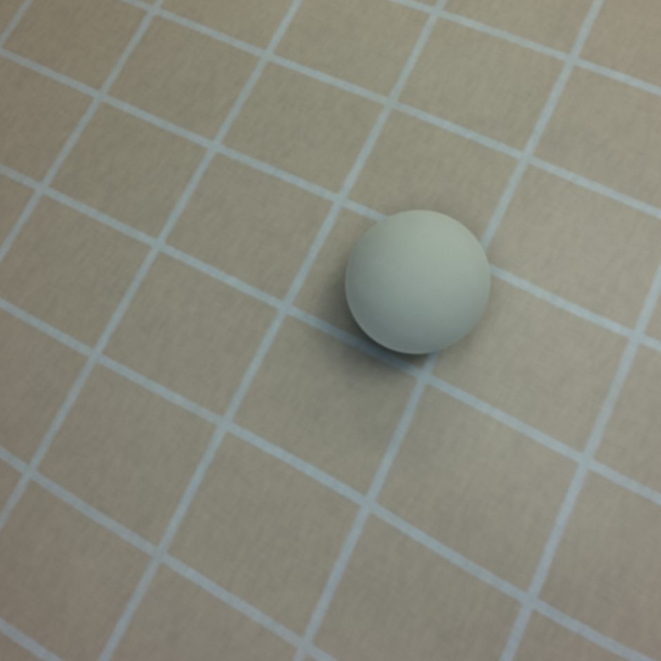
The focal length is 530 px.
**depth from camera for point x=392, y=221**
That's 13.9 centimetres.

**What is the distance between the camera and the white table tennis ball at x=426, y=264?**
Its depth is about 12.9 centimetres.

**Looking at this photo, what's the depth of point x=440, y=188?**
Roughly 17.5 centimetres.

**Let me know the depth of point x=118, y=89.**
The camera is 19.1 centimetres from point x=118, y=89.

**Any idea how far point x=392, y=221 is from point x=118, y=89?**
approx 12.2 centimetres

